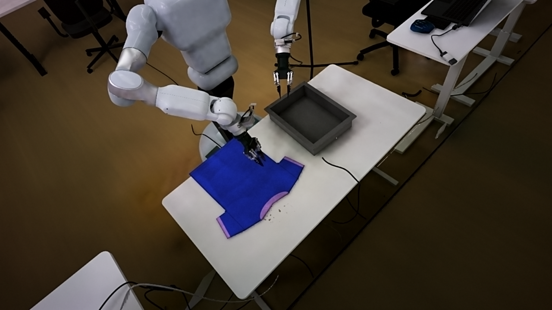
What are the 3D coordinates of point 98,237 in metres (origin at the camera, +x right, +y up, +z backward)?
(-1.272, -0.590, -2.178)

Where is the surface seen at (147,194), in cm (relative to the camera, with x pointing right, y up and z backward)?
(-98.7, -30.3, -233.1)

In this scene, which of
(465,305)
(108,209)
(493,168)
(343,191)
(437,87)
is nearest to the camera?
(343,191)

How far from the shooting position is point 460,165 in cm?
206.9

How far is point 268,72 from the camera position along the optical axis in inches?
116.47

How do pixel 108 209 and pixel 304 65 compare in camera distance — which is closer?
pixel 108 209

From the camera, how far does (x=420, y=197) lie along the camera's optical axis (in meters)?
1.979

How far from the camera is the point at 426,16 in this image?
1.546m

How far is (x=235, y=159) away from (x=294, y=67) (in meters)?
1.756

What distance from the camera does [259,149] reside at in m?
1.311

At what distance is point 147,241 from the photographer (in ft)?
6.879

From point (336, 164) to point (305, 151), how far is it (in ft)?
0.514

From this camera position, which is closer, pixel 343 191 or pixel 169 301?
pixel 343 191

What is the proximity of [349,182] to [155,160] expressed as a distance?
1.800 metres

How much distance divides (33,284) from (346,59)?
3040 mm

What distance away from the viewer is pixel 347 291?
172.3 centimetres

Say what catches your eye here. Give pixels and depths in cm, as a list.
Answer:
- mouse (416, 25): 146.1 cm
- tub (305, 104): 160.1 cm

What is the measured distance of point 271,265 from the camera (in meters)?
1.144
